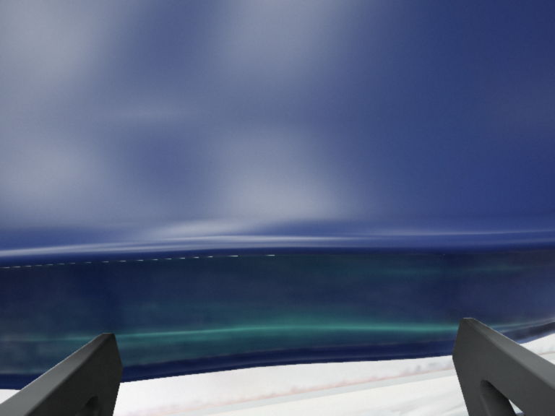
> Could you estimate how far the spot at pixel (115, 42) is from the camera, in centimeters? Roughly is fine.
about 9 centimetres
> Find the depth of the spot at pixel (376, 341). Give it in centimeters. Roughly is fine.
about 15 centimetres
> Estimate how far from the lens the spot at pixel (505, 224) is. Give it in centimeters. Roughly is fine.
about 9 centimetres
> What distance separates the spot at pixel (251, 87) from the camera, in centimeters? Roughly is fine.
about 9 centimetres
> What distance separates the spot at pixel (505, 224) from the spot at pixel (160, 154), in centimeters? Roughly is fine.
about 7 centimetres
